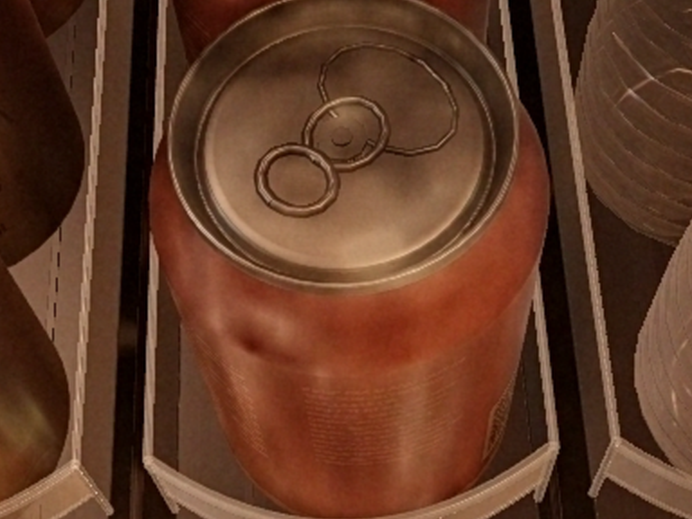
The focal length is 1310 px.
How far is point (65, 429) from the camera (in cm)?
30.1
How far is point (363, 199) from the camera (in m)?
0.20
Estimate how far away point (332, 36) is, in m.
0.21
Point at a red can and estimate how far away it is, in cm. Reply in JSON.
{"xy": [300, 242], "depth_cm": 19.6}
